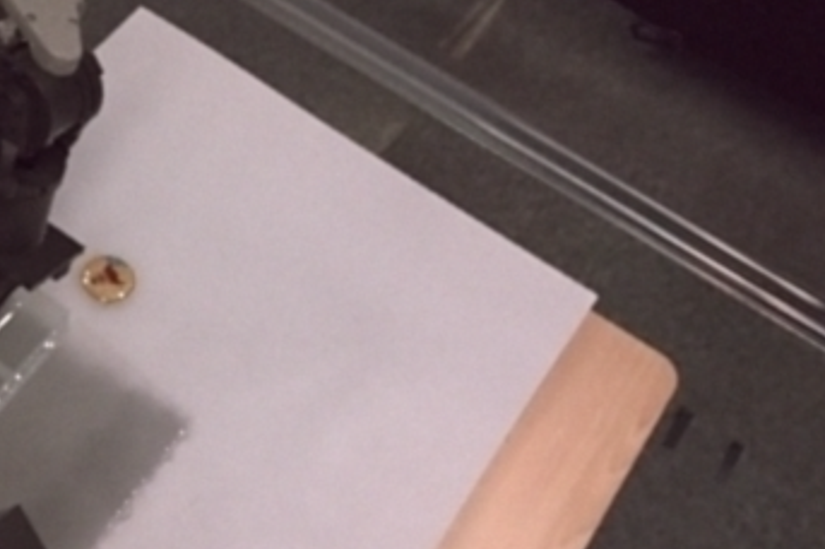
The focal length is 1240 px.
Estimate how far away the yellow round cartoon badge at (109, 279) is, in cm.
100.6
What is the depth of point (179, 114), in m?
1.10
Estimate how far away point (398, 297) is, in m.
1.05
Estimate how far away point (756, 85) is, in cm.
206.5
